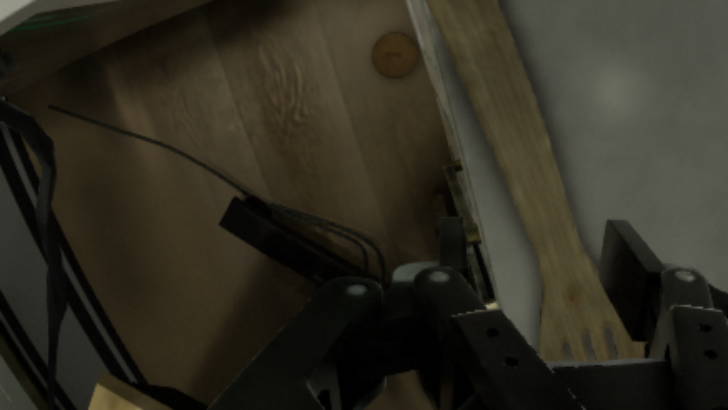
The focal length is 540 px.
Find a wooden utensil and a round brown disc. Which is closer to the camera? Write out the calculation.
Wooden utensil: at (498, 64), depth ≈ 22.0 cm
Round brown disc: at (388, 62), depth ≈ 109.2 cm
Depths: 22.0 < 109.2
Closer to the camera: wooden utensil
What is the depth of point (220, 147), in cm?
114.2
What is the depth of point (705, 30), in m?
0.226
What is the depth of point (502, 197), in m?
0.254
